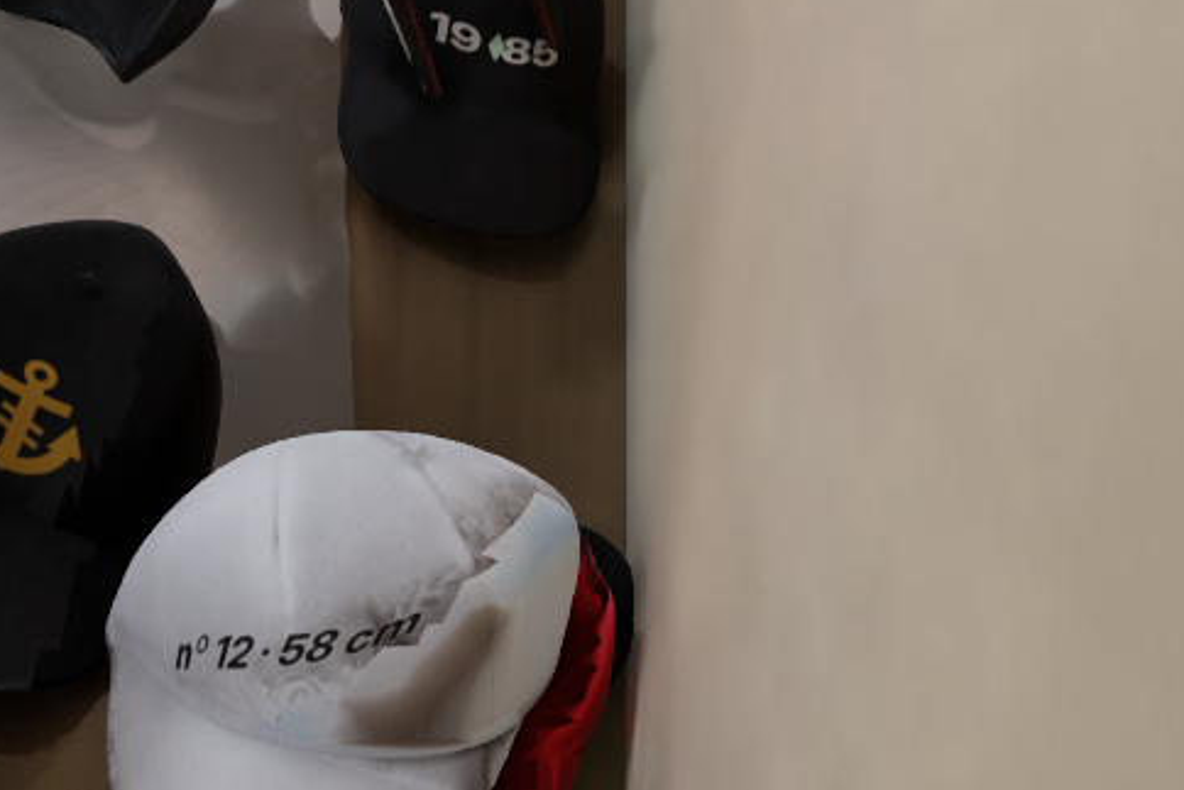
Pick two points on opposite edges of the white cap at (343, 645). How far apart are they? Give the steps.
Actual size ≈ 17.8 cm
Edge pixels: (139, 547), (518, 729)
Size in pixels = sqrt((518 - 139)^2 + (729 - 547)^2) = 420 px
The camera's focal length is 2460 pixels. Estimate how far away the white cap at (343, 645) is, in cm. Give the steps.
Distance = focal length * actual size / size in pixels = 2460 * 17.8 / 420 = 104.3 cm
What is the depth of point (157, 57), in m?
1.301
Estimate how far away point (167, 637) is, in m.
1.028
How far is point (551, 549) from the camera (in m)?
1.069
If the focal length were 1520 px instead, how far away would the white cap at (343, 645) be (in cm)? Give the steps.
Distance = focal length * actual size / size in pixels = 1520 * 17.8 / 420 = 64.4 cm
